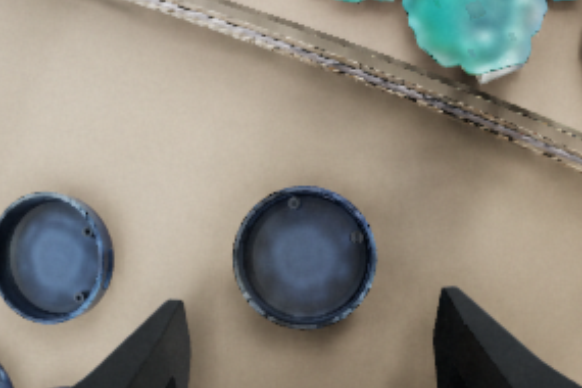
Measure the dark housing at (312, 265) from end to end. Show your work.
Actual span ≈ 3.0 cm
Edge pixels: (253, 206), (355, 308)
Span in pixels = sqrt((355 - 253)^2 + (308 - 206)^2) = 144 px
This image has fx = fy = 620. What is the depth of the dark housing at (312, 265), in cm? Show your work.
Distance = focal length * actual span / span in pixels = 620 * 3.0 / 144 = 12.9 cm
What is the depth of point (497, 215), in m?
0.135
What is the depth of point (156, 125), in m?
0.140
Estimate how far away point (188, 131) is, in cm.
14.0
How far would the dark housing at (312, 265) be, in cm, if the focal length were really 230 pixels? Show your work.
Distance = focal length * actual span / span in pixels = 230 * 3.0 / 144 = 4.8 cm
